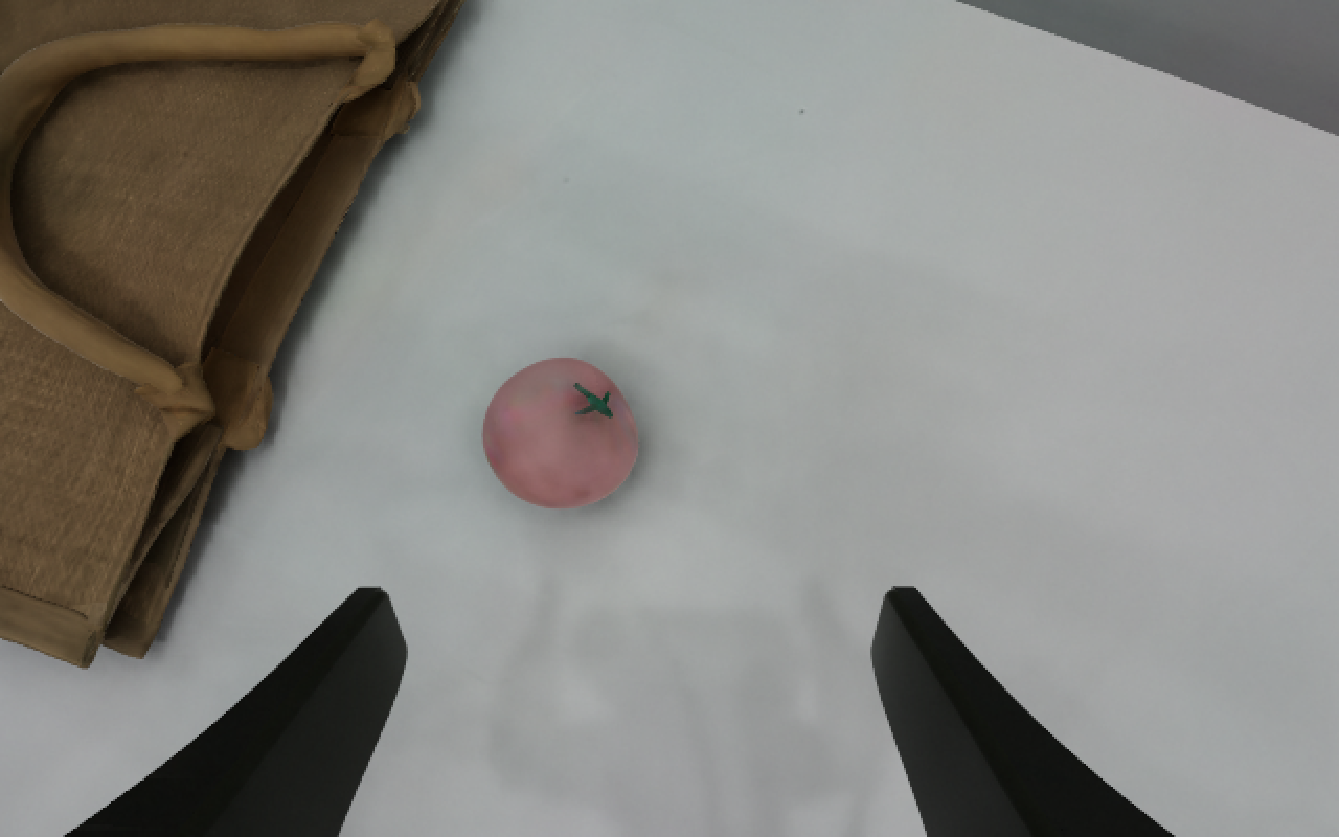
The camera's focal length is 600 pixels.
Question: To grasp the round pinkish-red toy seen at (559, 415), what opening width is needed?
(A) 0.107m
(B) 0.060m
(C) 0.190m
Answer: (B)

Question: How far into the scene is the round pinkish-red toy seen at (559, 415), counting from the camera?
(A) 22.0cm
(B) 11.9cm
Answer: (A)

